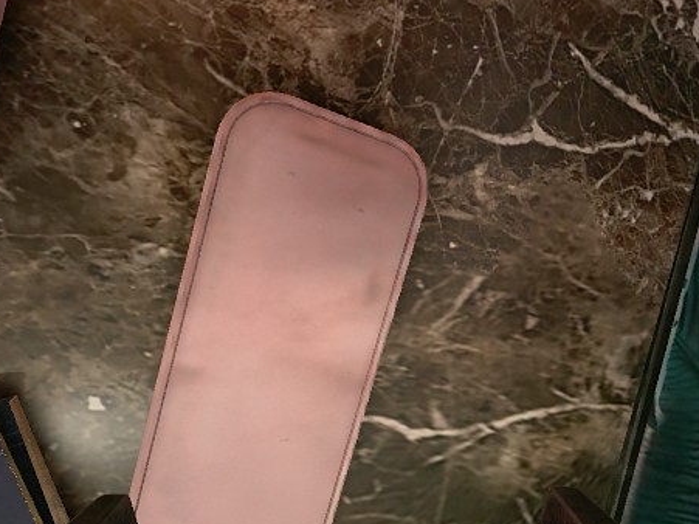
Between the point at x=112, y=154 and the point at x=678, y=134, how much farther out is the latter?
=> 8.9 centimeters.
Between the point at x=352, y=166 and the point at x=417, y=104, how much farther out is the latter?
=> 3.3 centimeters.
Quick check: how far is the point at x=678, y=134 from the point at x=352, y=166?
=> 21.6 centimeters.
